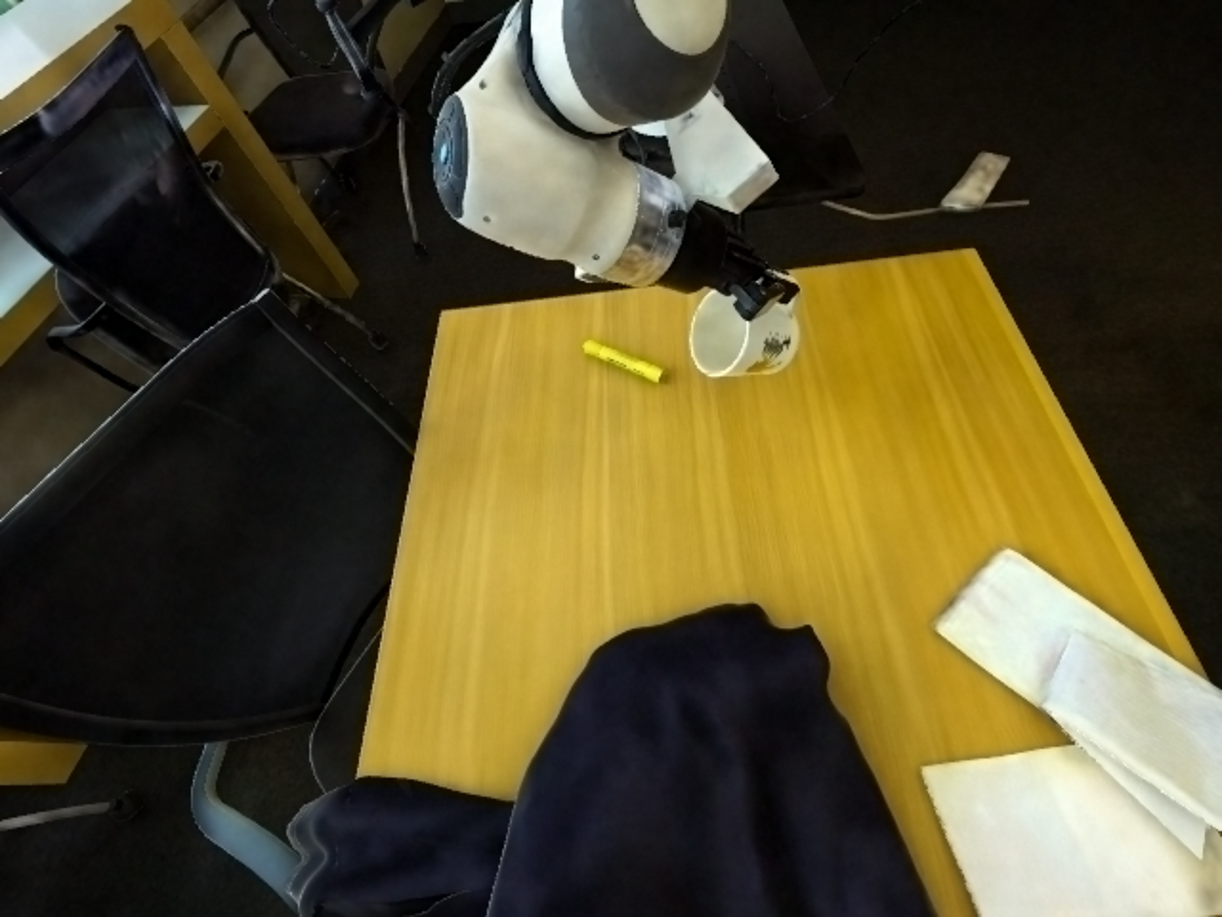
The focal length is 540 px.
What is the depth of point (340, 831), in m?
0.481
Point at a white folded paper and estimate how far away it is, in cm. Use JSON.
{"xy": [1016, 637], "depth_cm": 48.8}
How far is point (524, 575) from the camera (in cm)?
59.0
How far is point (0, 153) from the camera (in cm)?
84.4
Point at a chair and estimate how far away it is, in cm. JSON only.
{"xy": [132, 249], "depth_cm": 109.3}
